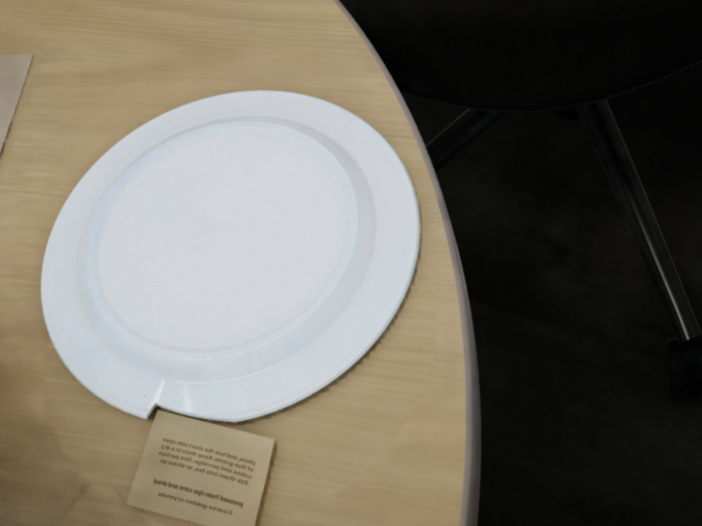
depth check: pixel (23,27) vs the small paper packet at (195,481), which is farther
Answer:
pixel (23,27)
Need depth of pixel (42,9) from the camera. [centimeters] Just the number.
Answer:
79.8
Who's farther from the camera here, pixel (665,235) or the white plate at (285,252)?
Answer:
pixel (665,235)
